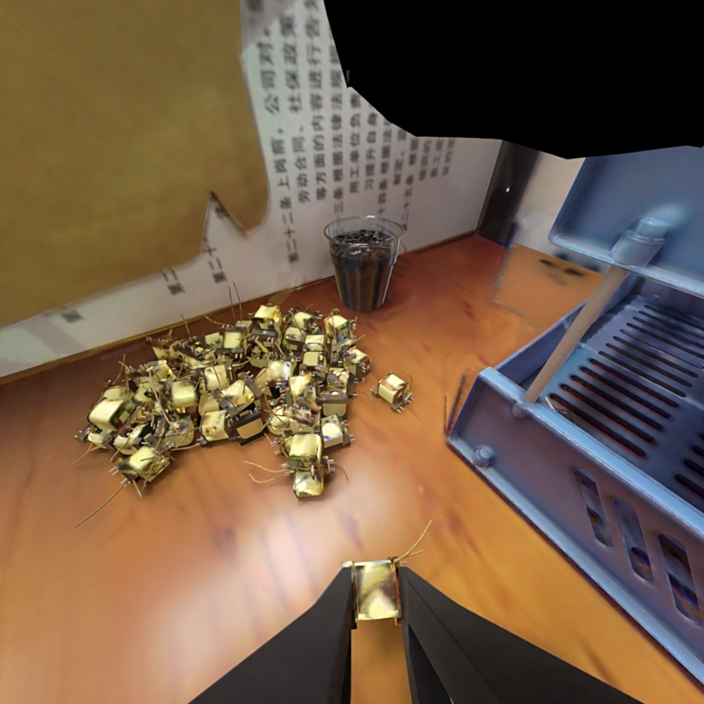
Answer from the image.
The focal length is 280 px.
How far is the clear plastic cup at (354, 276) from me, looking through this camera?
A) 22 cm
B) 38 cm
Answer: A
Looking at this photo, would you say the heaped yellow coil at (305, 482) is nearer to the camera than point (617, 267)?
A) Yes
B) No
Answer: B
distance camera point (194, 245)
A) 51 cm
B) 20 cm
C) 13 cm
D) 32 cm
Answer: B
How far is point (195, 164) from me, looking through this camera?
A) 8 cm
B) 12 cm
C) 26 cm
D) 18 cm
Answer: D
